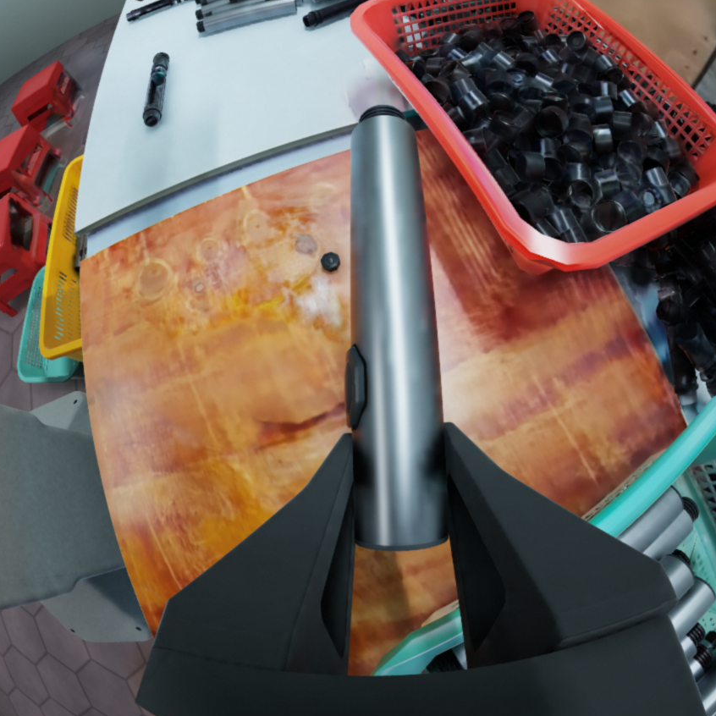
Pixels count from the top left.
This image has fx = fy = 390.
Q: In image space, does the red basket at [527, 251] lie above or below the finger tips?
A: The red basket at [527, 251] appears above the finger tips in the frame.
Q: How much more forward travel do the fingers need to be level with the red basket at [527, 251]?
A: The along-axis distance from the fingertips to the red basket at [527, 251] works out to 4.7 inches.
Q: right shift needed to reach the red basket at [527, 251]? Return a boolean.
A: true
